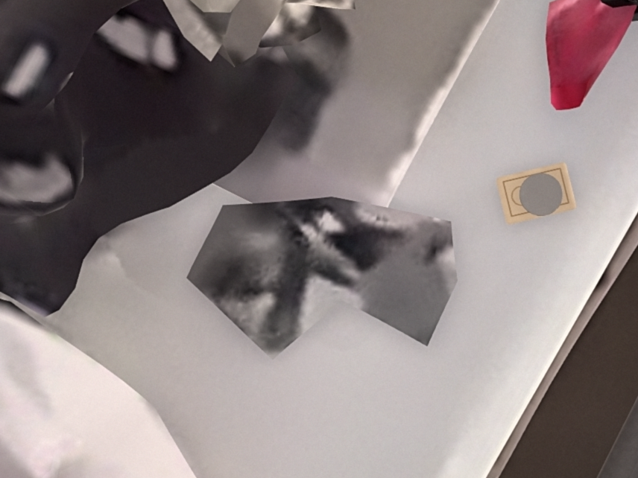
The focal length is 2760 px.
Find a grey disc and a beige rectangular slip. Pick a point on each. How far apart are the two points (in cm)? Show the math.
Grey disc: at (546, 200), depth ≈ 145.5 cm
Beige rectangular slip: at (509, 194), depth ≈ 145.9 cm
Offset across the image ≈ 2.0 cm
Depth offset = 145.9 - 145.5 = 0.4 cm
Straight-line distance = √(offset across the image² + depth offset²) = √(2.0² + 0.4²) = 2.0 cm
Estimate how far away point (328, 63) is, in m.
1.48
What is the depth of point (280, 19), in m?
1.43
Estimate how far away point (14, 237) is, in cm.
143.7
